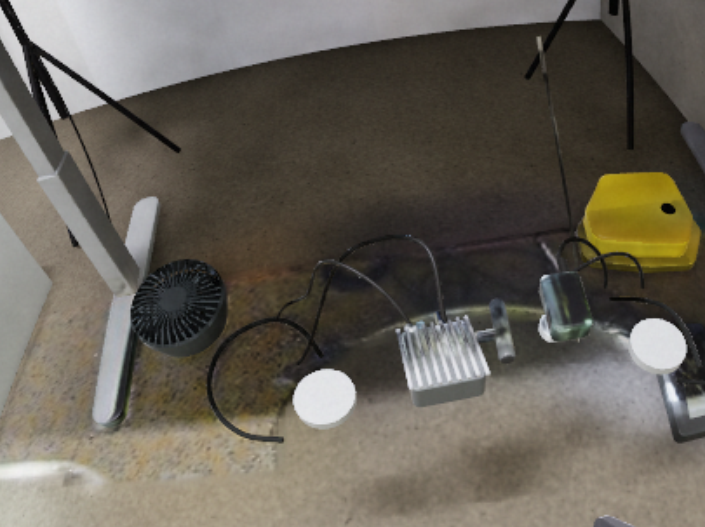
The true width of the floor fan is twenty centimetres.
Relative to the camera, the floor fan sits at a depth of one hundred fourteen centimetres.
